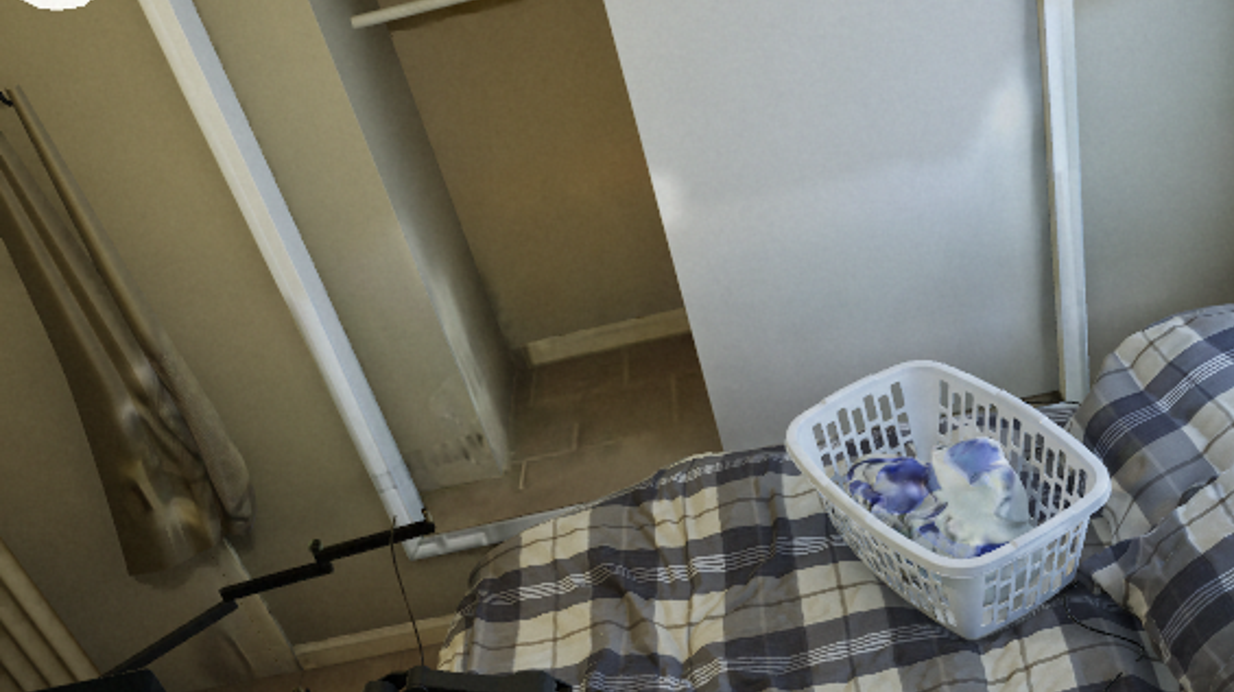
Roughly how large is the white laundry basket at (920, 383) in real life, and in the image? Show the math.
Actual size ≈ 59.4 cm
Edges: (832, 393), (1069, 582)
Apparent size = sqrt((1069 - 832)^2 + (582 - 393)^2) = 303 px
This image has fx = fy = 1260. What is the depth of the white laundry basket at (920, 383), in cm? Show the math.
Distance = focal length * actual size / apparent size = 1260 * 59.4 / 303 = 247.0 cm
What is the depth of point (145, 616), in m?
3.54
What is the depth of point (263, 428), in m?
3.19
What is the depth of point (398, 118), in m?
3.28
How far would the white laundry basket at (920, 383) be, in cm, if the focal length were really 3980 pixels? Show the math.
Distance = focal length * actual size / apparent size = 3980 * 59.4 / 303 = 780.2 cm
